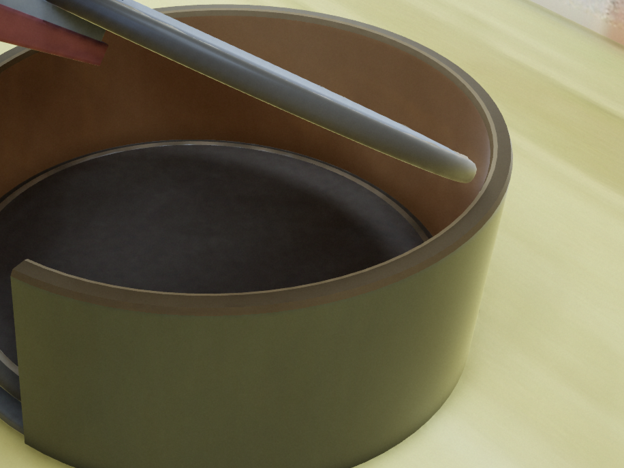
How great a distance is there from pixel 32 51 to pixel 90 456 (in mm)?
101

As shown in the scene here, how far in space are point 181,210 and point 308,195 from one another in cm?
3.2

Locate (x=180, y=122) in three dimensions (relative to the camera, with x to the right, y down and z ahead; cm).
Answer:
(-3.4, -2.9, 30.7)

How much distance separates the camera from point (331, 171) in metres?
0.30

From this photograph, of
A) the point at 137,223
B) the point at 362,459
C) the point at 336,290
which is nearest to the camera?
the point at 336,290

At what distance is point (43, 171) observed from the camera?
289 millimetres

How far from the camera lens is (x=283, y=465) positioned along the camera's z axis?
0.22m

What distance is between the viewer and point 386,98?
11.26 inches

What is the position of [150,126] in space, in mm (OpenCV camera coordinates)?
(-42, -28, 305)

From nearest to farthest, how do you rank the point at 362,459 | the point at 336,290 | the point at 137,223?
the point at 336,290 → the point at 362,459 → the point at 137,223

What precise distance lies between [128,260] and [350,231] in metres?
0.05

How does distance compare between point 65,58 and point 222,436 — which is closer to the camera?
point 222,436

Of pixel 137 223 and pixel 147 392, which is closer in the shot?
pixel 147 392

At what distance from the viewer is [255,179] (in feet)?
0.96

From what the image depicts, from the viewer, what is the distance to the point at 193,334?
0.642ft

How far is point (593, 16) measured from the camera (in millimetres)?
404

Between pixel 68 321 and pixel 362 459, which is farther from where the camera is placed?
pixel 362 459

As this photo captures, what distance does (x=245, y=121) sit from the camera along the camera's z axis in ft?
1.01

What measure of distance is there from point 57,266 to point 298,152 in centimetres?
7.9

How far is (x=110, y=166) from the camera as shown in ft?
0.96

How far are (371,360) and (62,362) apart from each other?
0.06 metres

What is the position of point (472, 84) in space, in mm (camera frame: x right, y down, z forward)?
(35, -33, 259)

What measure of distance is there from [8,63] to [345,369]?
0.365ft
